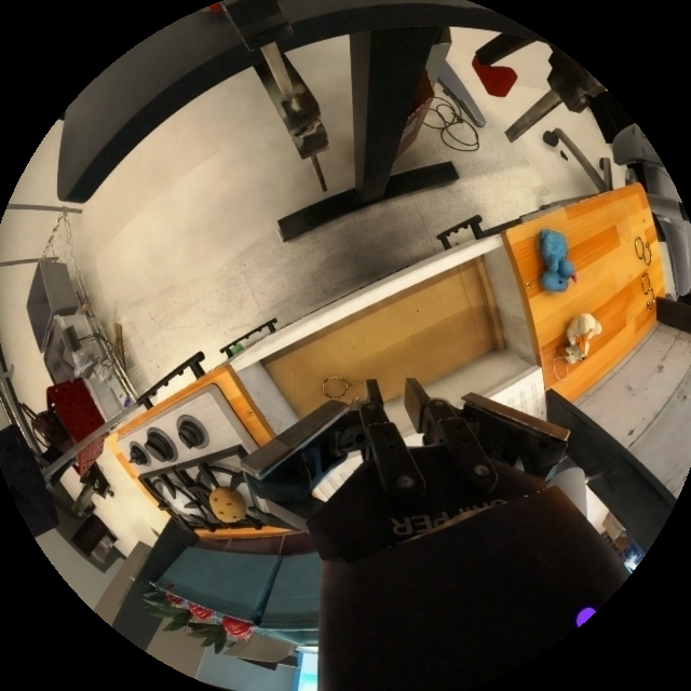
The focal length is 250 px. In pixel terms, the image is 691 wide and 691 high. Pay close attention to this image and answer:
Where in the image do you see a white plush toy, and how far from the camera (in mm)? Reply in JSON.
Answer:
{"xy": [583, 327], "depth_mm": 185}

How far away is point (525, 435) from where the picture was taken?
8.4 cm

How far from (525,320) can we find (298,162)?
32.25 inches

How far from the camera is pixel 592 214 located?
0.179 meters

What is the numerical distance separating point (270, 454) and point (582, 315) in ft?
1.072

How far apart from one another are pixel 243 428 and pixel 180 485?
190mm

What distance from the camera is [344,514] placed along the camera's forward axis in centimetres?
6.1

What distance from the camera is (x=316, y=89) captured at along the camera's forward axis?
588 millimetres

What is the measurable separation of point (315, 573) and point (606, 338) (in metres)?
0.488

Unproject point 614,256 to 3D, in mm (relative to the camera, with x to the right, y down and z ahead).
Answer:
(373, -123, 188)

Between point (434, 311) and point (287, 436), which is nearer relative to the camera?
point (287, 436)

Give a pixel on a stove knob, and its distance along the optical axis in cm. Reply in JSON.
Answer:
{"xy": [154, 449], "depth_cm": 25.3}

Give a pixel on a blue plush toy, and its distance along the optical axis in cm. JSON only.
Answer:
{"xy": [554, 252], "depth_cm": 18.1}

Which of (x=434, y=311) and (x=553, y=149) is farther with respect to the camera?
(x=553, y=149)

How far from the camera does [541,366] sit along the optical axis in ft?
0.776

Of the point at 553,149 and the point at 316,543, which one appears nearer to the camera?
the point at 316,543

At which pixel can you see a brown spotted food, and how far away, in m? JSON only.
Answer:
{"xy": [221, 504], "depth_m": 0.241}

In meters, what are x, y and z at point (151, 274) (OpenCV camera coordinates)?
(-0.801, -0.292, 0.799)

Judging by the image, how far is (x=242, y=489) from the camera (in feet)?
0.904

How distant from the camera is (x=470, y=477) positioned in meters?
0.064

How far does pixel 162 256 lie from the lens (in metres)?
0.779
